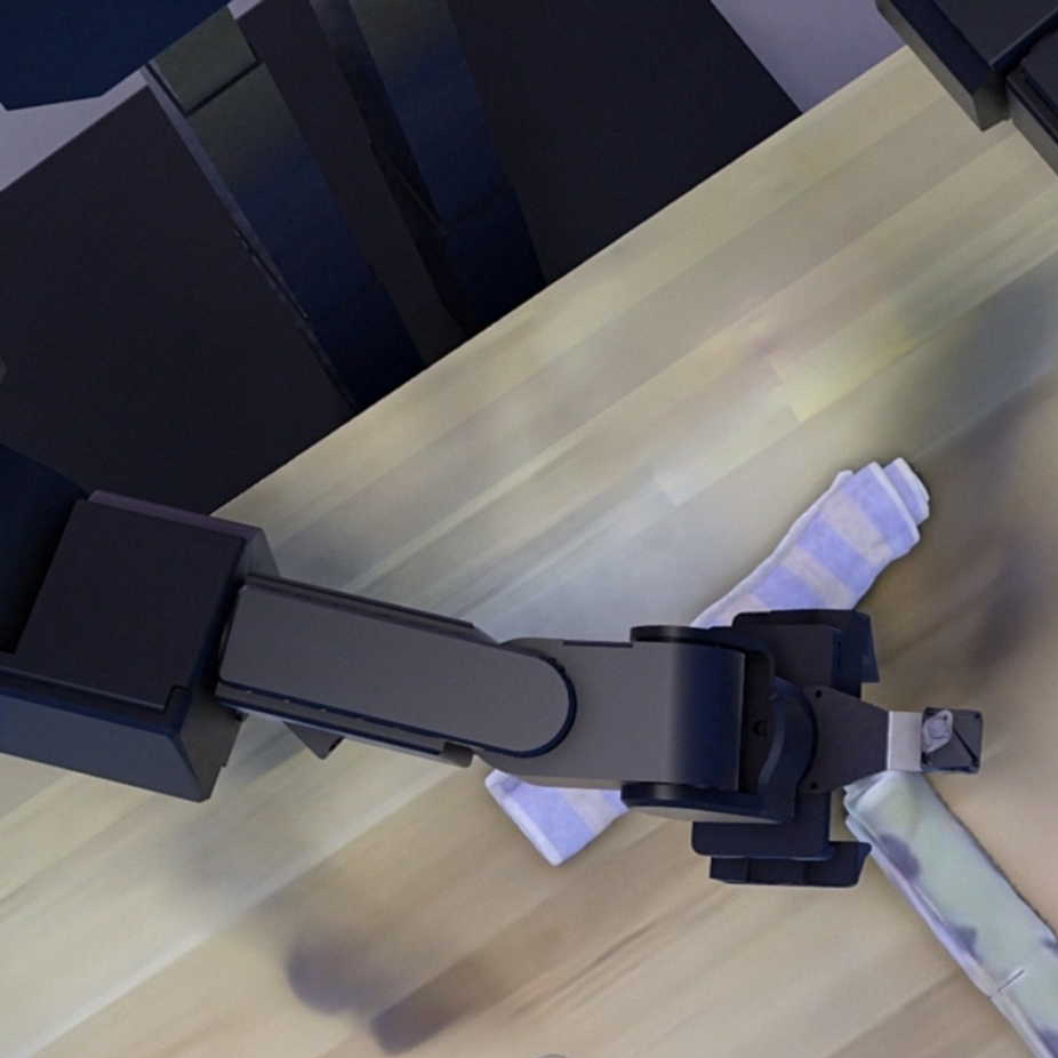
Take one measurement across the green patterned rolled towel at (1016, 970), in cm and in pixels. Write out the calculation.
True size ≈ 4.3 cm
Edges: (986, 995), (1055, 939)
Apparent size = √((1055 - 986)² + (995 - 939)²) = 89 px
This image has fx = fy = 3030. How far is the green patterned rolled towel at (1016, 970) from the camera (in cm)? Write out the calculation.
Depth = focal length × true size / apparent size = 3030 × 4.3 / 89 = 146.4 cm
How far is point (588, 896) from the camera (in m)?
1.52
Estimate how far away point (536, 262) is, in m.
1.89
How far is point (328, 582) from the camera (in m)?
1.56
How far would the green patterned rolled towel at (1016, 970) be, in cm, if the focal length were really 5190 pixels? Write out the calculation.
Depth = focal length × true size / apparent size = 5190 × 4.3 / 89 = 250.8 cm
